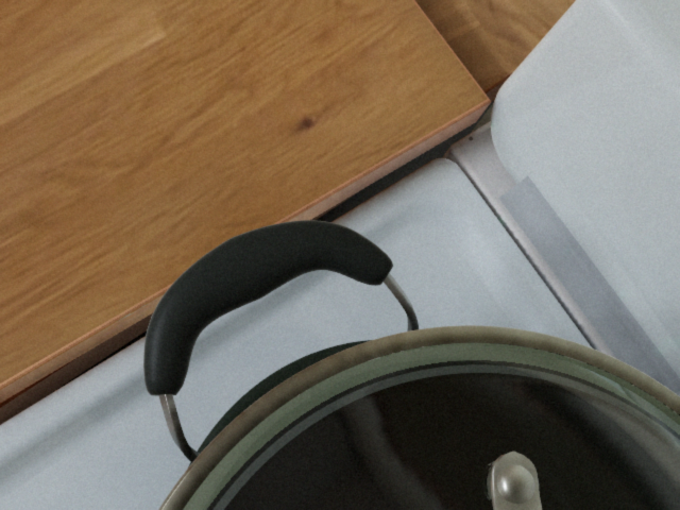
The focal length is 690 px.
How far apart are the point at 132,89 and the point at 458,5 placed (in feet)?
0.570

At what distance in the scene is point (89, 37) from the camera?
0.304 metres

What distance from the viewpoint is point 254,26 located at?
314mm

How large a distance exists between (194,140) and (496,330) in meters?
0.177

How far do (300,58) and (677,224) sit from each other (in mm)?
175

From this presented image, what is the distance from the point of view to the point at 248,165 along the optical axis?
0.299m

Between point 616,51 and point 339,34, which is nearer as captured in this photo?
point 616,51

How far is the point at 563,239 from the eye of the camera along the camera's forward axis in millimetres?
327

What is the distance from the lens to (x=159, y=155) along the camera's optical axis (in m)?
0.296

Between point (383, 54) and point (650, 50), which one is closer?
point (650, 50)

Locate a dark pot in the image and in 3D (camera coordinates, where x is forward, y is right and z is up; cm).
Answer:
(257,256), at (20.6, -2.5, 0.0)

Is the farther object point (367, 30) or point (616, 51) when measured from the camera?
point (367, 30)

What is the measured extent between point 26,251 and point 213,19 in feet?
0.429

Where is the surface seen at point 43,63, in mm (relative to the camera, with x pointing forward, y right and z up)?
(299, -129, 83)

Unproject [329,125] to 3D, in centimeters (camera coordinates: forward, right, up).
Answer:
(30.8, -0.5, 5.8)

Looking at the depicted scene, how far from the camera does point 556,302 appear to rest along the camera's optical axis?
32.5cm

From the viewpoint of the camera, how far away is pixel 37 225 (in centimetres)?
28.4

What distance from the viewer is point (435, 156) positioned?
0.528m
